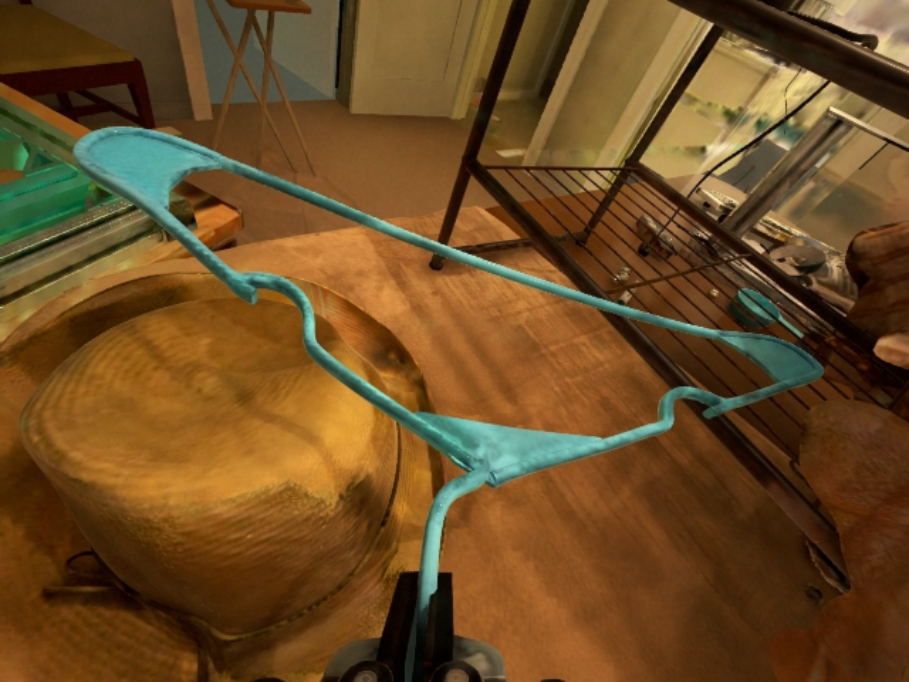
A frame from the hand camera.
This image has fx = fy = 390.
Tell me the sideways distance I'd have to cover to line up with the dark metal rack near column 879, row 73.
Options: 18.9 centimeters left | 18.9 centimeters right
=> 18.9 centimeters right
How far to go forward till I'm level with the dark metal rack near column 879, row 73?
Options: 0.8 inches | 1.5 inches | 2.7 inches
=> 1.5 inches
